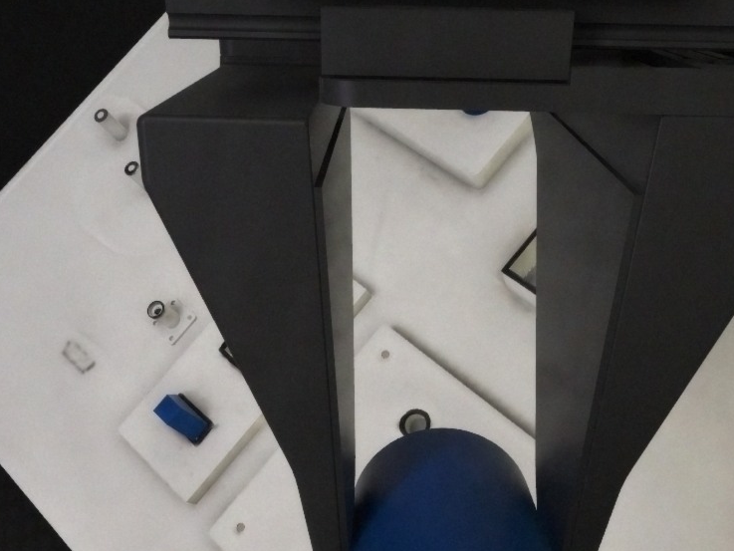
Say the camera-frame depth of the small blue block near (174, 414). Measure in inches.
13.1 in from the camera.
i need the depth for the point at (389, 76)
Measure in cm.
That's 9.7 cm.
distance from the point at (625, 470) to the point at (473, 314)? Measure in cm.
They're about 22.6 cm apart.
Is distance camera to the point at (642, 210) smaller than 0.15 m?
Yes.
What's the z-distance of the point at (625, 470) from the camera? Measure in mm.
Roughly 114 mm.
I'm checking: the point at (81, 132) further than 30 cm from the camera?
Yes.
